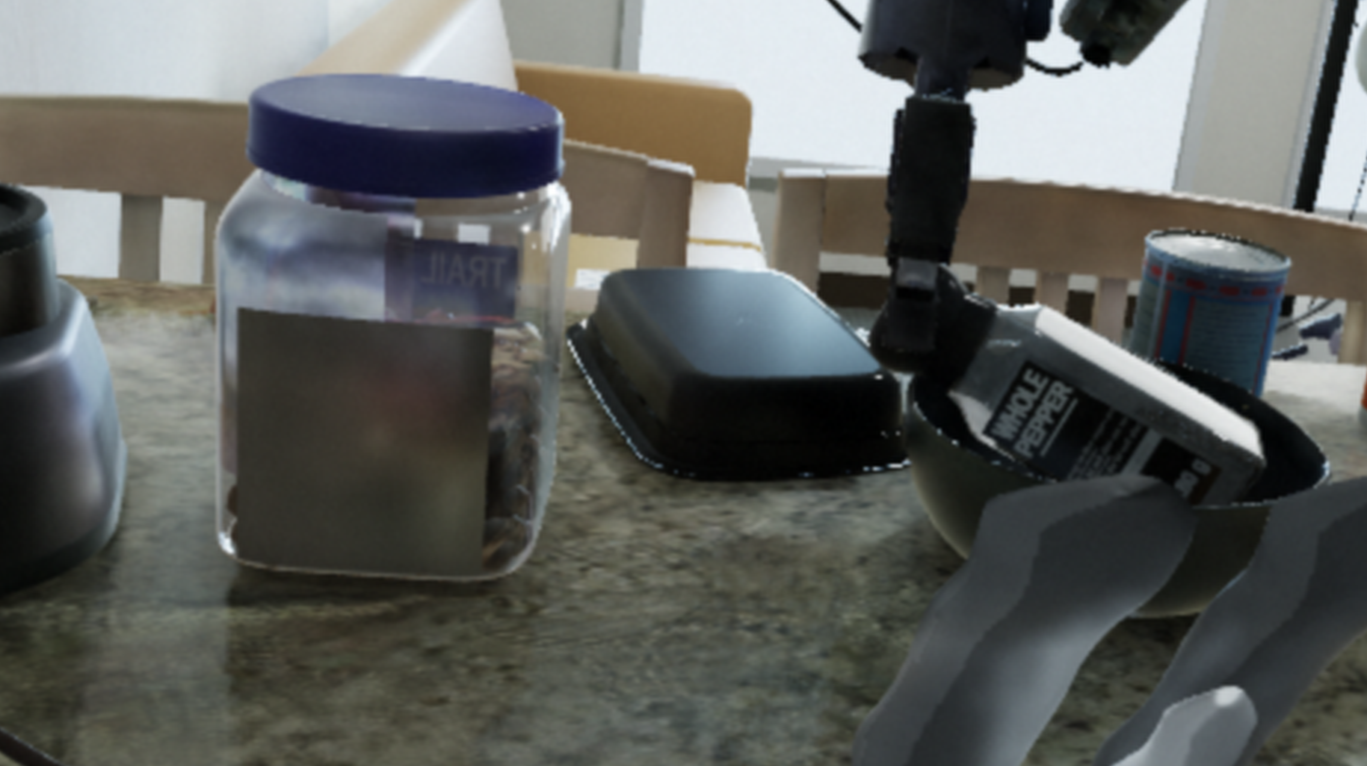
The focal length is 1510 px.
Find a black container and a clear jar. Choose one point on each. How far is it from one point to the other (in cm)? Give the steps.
Black container: pixel (711, 383), depth ≈ 70.3 cm
Clear jar: pixel (409, 365), depth ≈ 54.2 cm
Offset in the image plane ≈ 8.9 cm
Depth offset = 70.3 - 54.2 = 16.1 cm
Straight-line distance = sqrt(offset in the image plane^2 + depth offset^2) = sqrt(8.9^2 + 16.1^2) = 18.4 cm
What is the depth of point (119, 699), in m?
0.480
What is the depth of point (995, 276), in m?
1.095
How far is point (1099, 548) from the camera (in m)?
0.229
